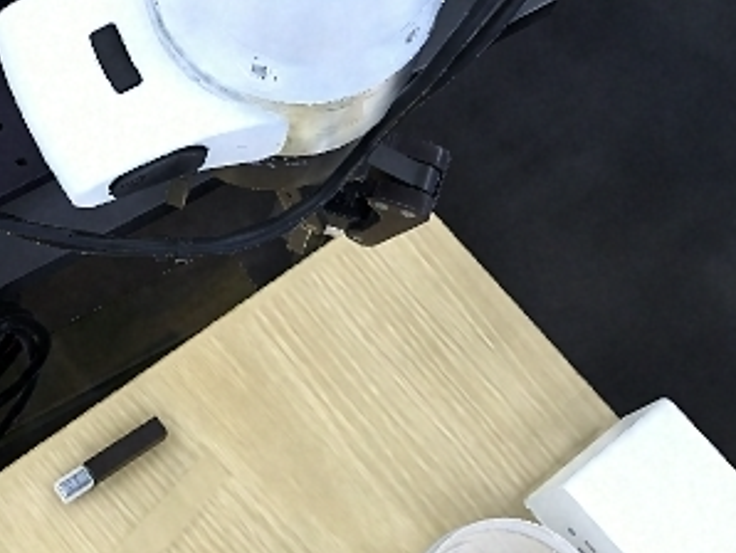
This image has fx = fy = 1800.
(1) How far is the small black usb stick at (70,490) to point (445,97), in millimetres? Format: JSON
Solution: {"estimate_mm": 1101}
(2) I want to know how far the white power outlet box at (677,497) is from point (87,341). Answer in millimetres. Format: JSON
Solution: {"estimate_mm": 902}
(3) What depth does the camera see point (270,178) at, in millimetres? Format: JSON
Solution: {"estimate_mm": 600}
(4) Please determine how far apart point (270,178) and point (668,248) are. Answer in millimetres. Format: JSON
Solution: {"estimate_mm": 1320}
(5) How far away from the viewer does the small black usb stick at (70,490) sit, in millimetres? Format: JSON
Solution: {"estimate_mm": 870}
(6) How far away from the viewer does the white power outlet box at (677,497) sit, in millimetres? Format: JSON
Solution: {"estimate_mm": 874}
